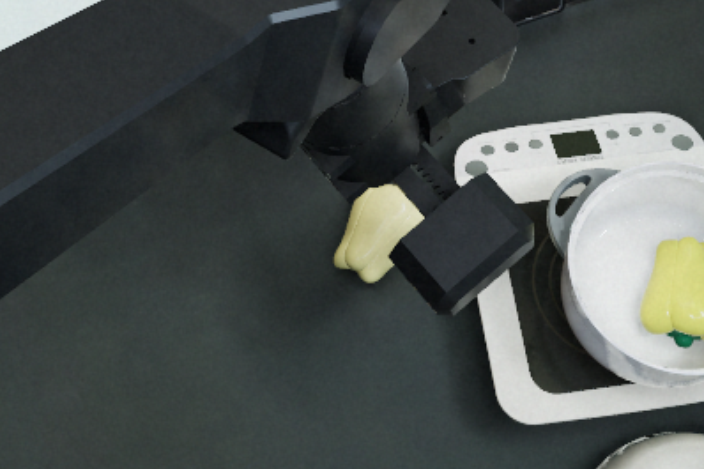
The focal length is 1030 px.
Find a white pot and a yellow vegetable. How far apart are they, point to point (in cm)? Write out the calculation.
White pot: at (611, 232), depth ≈ 59.3 cm
Yellow vegetable: at (703, 310), depth ≈ 54.6 cm
Difference in the image plane ≈ 5.5 cm
Depth difference = 59.3 − 54.6 = 4.7 cm
Distance = √(difference in the image plane² + depth difference²) = √(5.5² + 4.7²) = 7.2 cm
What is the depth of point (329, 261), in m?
0.627
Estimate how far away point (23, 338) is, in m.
0.608
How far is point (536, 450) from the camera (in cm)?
58.3
